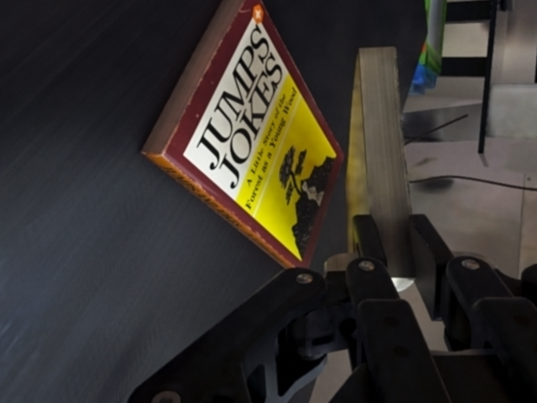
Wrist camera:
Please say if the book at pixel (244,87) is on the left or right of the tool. Left
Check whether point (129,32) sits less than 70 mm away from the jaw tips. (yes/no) No
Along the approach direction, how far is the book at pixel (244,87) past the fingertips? 7.4 cm
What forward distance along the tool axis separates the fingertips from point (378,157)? 1.3 cm
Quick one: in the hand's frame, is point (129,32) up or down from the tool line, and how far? Up by 7.8 cm
